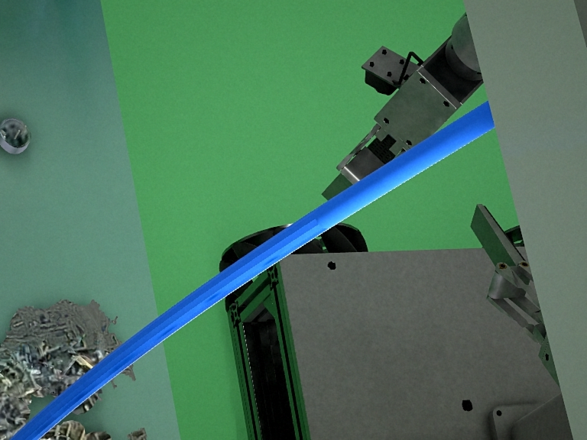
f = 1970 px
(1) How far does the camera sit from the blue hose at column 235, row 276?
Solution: Roughly 0.699 m.
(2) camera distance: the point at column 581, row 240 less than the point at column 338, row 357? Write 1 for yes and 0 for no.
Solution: 1
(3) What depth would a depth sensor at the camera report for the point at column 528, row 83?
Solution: Roughly 0.574 m.
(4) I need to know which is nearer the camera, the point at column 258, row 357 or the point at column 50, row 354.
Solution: The point at column 50, row 354.
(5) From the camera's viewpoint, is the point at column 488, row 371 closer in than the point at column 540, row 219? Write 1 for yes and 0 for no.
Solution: 0
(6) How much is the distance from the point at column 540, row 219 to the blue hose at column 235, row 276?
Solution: Roughly 0.159 m.
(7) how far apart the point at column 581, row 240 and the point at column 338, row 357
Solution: Roughly 1.552 m.
